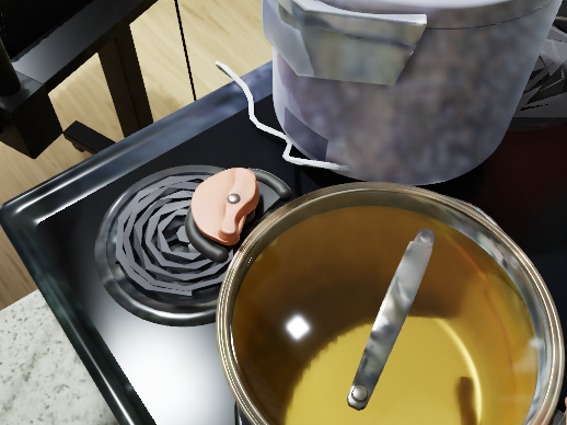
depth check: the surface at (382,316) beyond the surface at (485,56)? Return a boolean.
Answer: false
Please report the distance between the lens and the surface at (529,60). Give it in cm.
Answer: ~54.3 cm
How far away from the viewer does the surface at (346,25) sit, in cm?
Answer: ~48.6 cm
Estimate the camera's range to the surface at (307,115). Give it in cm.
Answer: ~60.0 cm
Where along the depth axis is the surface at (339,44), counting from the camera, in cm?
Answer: ~50.7 cm
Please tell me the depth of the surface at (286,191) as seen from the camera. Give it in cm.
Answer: ~47.8 cm
